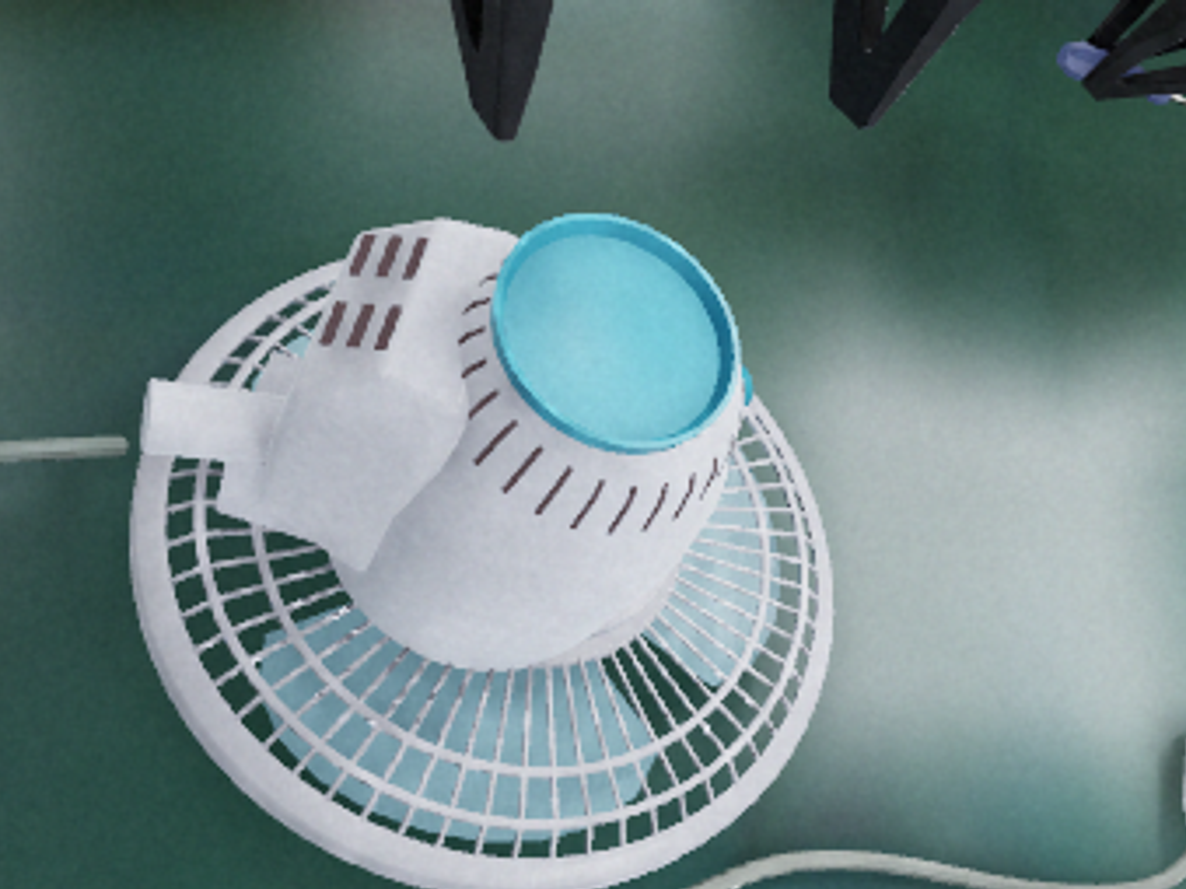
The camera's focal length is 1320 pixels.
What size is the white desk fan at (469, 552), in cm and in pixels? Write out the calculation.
Real size ≈ 21.8 cm
Edges: (296, 276), (666, 864)
Size in pixels = √((666 − 296)² + (864 − 276)²) = 695 px
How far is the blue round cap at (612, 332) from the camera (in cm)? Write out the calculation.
Real size ≈ 5.8 cm
Edges: (521, 241), (706, 426)
Size in pixels = √((706 − 521)² + (426 − 241)²) = 262 px
Depth = focal length × real size / size in pixels = 1320 × 5.8 / 262 = 29.2 cm
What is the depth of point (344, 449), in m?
0.307
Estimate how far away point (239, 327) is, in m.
0.403
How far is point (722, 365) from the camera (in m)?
0.309
